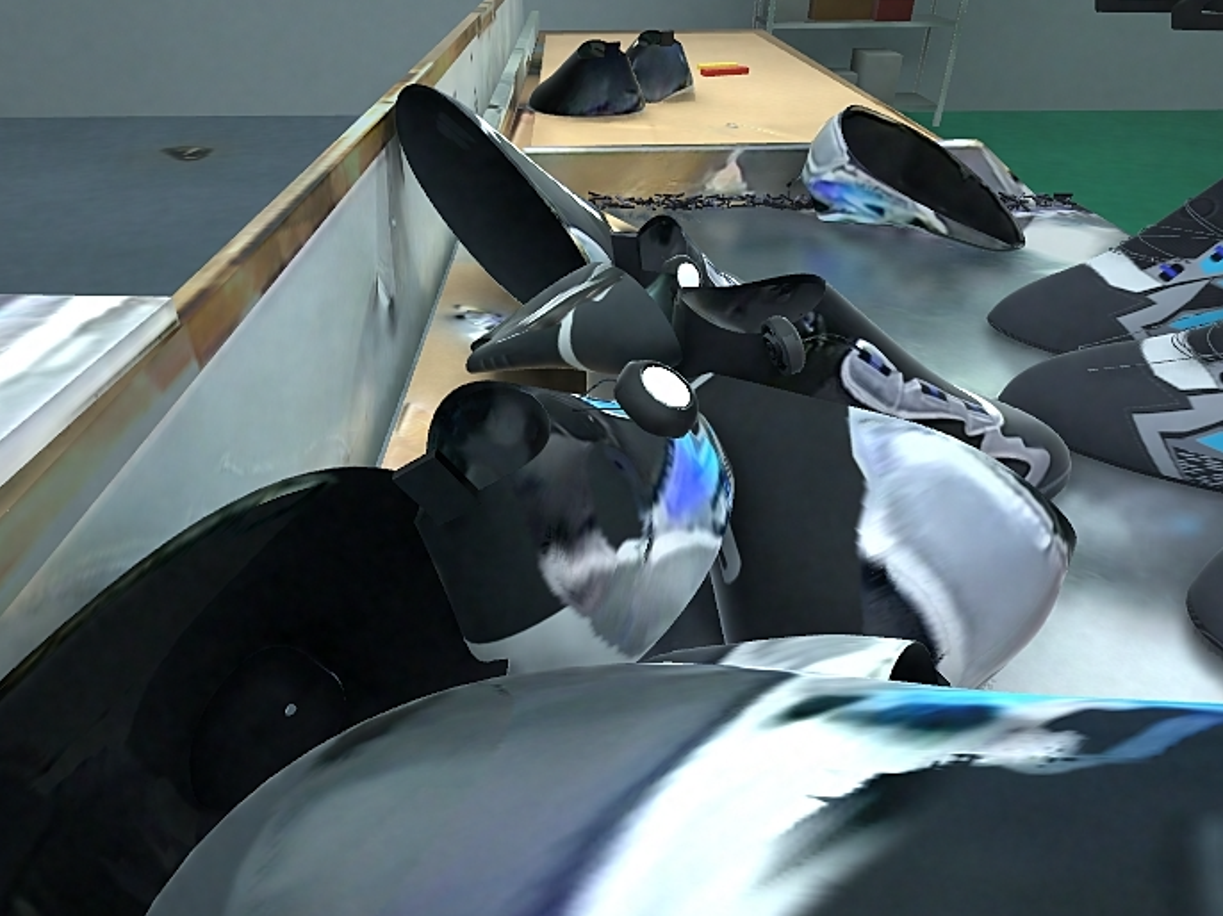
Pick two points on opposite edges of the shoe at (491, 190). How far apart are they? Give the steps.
Physical size ≈ 8.7 cm
Endpoints: (451, 231), (525, 156)
Size in pixels = √((525 − 451)² + (231 − 156)²) = 105 px
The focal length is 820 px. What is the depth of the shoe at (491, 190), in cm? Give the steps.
Distance = focal length × physical size / size in pixels = 820 × 8.7 / 105 = 67.9 cm
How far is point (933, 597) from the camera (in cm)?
30.6
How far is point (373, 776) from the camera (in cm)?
13.3
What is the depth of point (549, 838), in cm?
12.3
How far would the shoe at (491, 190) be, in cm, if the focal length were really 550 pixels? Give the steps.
Distance = focal length × physical size / size in pixels = 550 × 8.7 / 105 = 45.6 cm
